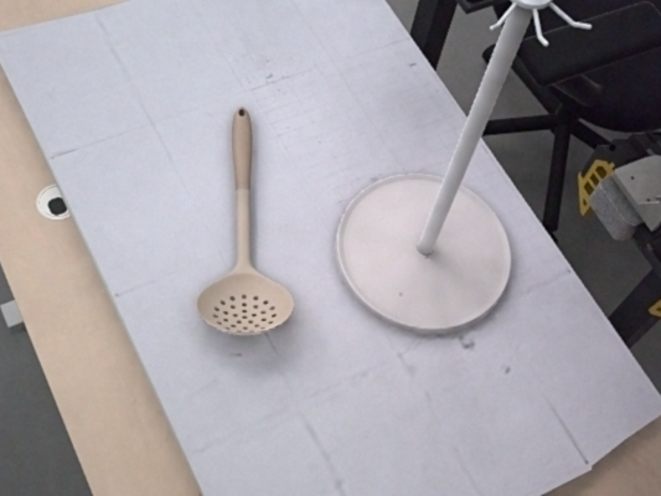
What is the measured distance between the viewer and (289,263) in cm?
105.1

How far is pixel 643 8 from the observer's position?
1424 mm

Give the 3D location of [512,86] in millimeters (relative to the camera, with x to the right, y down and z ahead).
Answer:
(433, -384, 2137)

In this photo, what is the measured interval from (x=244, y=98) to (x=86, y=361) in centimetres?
39.0

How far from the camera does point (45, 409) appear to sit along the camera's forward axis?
1.610m

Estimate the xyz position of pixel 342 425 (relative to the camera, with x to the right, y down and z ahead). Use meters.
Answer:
(0.013, 0.190, 0.964)

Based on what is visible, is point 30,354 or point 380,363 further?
point 30,354

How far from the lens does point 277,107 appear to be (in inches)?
45.60

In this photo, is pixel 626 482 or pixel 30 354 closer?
pixel 626 482

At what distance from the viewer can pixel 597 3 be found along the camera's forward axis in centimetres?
165.3

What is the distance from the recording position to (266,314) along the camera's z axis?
39.33 inches

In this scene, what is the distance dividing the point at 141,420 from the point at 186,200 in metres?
0.267

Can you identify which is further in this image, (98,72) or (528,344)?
(98,72)

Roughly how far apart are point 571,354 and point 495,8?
846mm

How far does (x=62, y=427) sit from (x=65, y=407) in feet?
2.235

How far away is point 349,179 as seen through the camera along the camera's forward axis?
111.7 centimetres

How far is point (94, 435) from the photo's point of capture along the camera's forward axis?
0.950 meters
